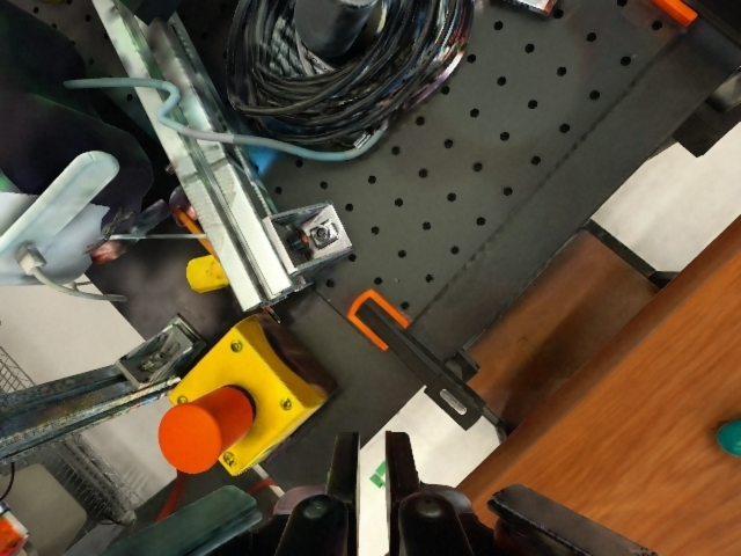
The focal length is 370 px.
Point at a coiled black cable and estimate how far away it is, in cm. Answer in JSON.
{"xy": [274, 17], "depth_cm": 25.0}
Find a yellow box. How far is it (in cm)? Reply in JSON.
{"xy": [244, 432], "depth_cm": 21.6}
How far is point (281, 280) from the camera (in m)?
0.231
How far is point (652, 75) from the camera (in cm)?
23.1
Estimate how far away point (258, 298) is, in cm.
23.4
